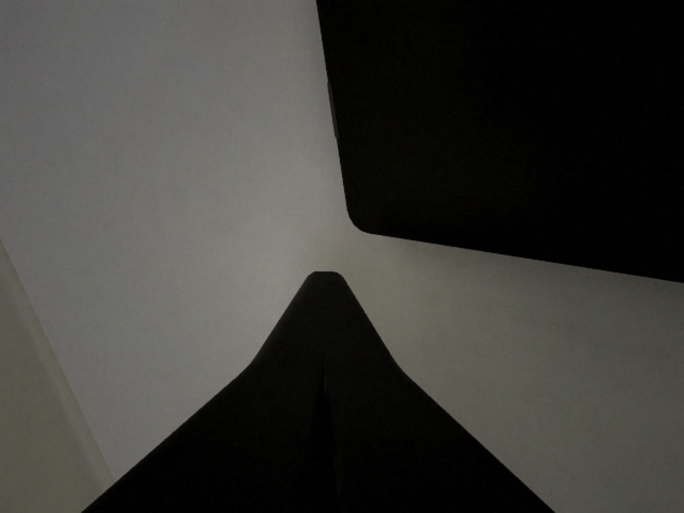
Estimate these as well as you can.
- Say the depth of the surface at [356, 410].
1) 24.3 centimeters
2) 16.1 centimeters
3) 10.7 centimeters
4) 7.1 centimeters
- 4
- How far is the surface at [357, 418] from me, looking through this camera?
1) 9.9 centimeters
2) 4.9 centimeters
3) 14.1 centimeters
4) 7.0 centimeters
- 4
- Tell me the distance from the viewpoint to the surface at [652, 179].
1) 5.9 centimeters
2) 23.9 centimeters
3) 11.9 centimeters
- 3
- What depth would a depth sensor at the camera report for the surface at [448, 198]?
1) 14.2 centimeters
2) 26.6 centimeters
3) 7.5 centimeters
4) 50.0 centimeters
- 1
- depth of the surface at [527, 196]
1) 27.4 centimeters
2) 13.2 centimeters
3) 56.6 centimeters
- 2
